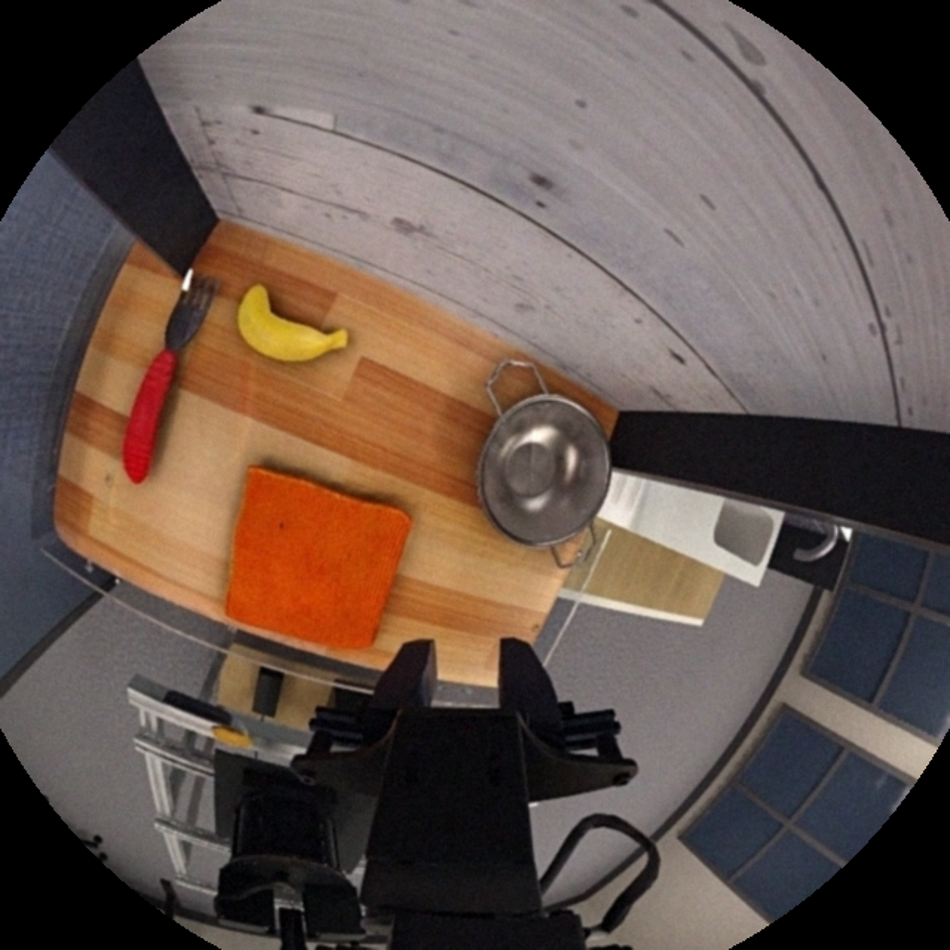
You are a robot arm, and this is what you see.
Operator: How far is the orange cloth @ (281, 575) beyond where the jaws currently end, along the gripper axis?
[A] 60 millimetres
[B] 105 millimetres
Robot: A
Operator: How far the fingers are from point (385, 440)?
[A] 135 millimetres
[B] 88 millimetres
Robot: A
Operator: lateral delta fingertips to the orange cloth
[A] 114 millimetres to the right
[B] 114 millimetres to the left
Robot: B
Operator: Does the end effector need a leftward or rightward shift to align with the silver metal wok?
[A] right
[B] left
Robot: A
Operator: Which direction along the image's vertical axis must the gripper shift to point at the yellow banana?
[A] down
[B] up
Robot: B
Operator: Estimate the left/right move needed to align the gripper with the red handled fork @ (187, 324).
[A] 170 millimetres to the left
[B] 170 millimetres to the right
Robot: A
Operator: Which way must you shift to be aligned with the yellow banana: left or right?
[A] right
[B] left
Robot: B
Operator: Is the pointing axis of your fingers within 45 millimetres of point (358, 664)?
[A] Yes
[B] No
Robot: B
